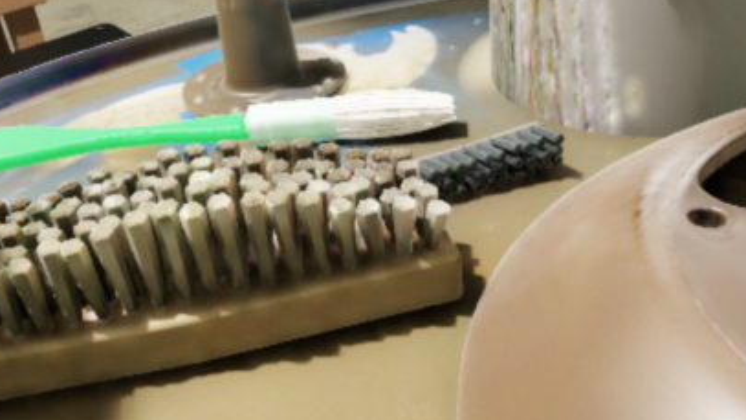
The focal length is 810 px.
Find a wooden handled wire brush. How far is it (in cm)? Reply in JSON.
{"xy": [87, 285], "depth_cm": 15.0}
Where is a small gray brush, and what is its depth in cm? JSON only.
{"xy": [499, 151], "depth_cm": 19.8}
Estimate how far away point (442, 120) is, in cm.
22.4
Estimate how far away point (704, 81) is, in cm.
20.4
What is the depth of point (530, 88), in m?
0.23
